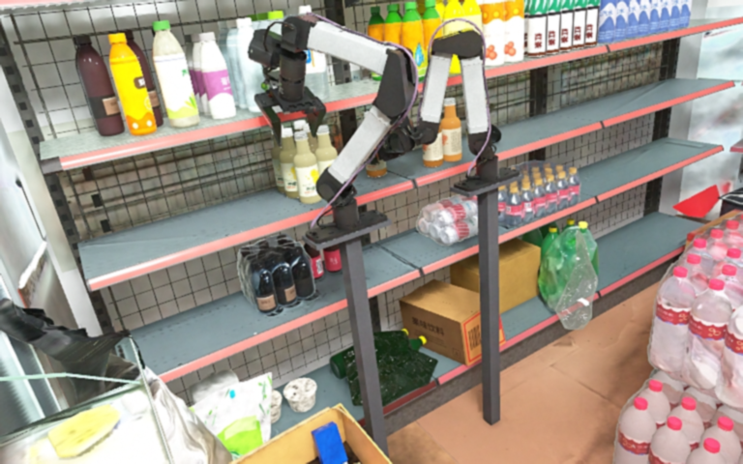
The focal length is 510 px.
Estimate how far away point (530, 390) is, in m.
1.93
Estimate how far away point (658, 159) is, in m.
2.40
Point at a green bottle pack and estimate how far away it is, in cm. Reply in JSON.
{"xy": [579, 253], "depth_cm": 202.1}
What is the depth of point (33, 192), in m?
1.35
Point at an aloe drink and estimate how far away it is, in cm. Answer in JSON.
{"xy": [175, 90], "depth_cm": 116.6}
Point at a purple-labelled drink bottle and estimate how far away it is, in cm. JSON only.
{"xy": [216, 99], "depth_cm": 123.7}
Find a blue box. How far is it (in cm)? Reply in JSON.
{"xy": [332, 450], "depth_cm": 135.7}
